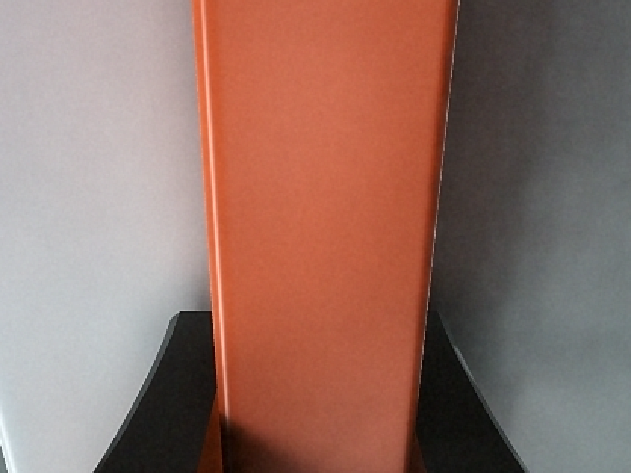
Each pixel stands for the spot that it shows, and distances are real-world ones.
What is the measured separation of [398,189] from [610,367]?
0.061 m

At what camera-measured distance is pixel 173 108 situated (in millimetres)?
113

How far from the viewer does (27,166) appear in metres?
0.118

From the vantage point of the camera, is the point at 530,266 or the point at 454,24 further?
the point at 530,266

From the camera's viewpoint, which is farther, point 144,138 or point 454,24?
point 144,138

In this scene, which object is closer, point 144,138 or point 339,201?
point 339,201

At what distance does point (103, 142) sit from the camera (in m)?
0.115

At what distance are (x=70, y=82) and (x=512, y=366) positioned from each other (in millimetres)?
63

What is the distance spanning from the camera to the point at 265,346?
0.324ft

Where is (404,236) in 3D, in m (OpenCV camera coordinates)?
(0.007, 0.000, 0.087)

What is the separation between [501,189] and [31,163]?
0.051m

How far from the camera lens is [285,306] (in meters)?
0.095

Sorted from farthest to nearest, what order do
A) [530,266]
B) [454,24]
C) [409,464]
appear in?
[530,266] → [409,464] → [454,24]

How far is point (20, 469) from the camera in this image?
5.91 inches

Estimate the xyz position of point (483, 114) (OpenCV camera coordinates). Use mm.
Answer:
(17, -13, 112)

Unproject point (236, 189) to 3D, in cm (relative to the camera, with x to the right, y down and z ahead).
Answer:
(-0.6, -0.4, 8.8)

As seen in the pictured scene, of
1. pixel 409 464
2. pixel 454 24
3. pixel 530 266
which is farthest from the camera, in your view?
pixel 530 266

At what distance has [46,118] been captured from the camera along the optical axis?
4.48 inches

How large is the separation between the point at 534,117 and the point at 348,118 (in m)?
0.037

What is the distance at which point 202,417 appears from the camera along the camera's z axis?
106 millimetres

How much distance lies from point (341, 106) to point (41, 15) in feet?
0.132

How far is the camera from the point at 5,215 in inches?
4.80
